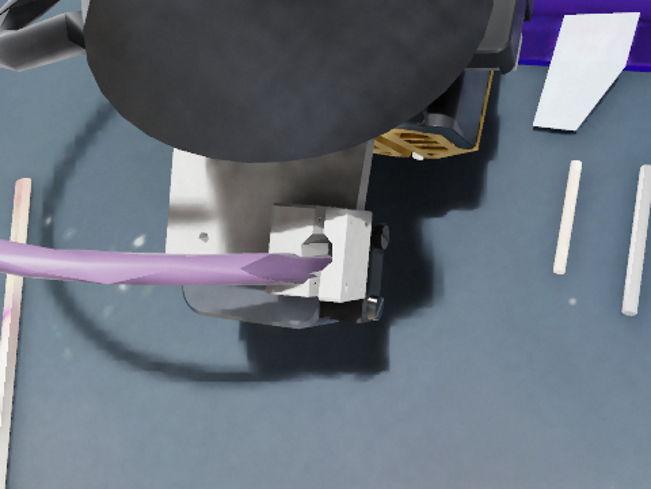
Prompt: Tell me how far into the scene the long wooden stick at (x=10, y=348) sits, measured from the camera. (Unit: inches) Just the number.
Response: 15.0

Prompt: please estimate depth for the white stick at (x=642, y=204)
(Unit: inches) Just the number.
Response: 12.4

Prompt: Depth estimate for the spot at (x=7, y=14), please. (Unit: inches) Just the number.
Response: 6.4

Prompt: What's the front-to-back distance from the spot at (x=98, y=6) to the spot at (x=377, y=249), relative to the camera? (Unit: inches) Just the number.
Response: 4.2

Prompt: Which is nearer to us in this shot, the spot at (x=46, y=2) or the spot at (x=536, y=52)?
Response: spot at (x=46, y=2)

